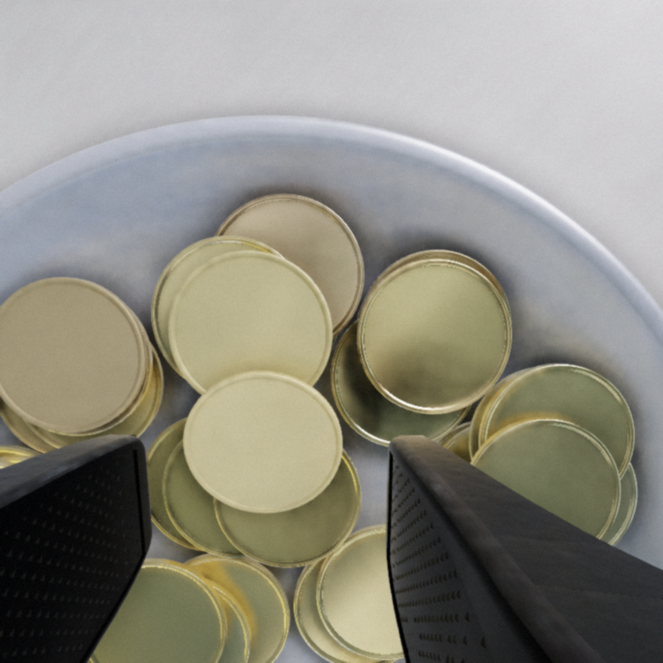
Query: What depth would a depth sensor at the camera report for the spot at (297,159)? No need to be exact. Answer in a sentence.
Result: The spot at (297,159) appears at a camera distance of 8 cm.
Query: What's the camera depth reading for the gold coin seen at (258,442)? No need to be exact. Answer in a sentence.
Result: The gold coin seen at (258,442) sits 9 cm from the camera.
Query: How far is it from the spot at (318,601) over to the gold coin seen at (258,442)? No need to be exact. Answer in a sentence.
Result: The Euclidean distance from the spot at (318,601) to the gold coin seen at (258,442) measures 4 cm.
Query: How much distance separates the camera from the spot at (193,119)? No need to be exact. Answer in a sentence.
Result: The spot at (193,119) lies at roughly 10 cm from the camera.
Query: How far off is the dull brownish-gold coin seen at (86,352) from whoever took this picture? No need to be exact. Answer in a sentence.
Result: The camera is separated from the dull brownish-gold coin seen at (86,352) by 9 cm.
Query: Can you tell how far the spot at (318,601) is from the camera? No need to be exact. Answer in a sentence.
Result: The depth of the spot at (318,601) is 10 cm.
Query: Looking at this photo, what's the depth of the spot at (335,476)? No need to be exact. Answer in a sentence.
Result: Seen from the camera, the spot at (335,476) lies at a depth of 9 cm.
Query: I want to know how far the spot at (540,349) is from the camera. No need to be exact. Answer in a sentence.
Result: The photo places the spot at (540,349) at a depth of 10 cm.
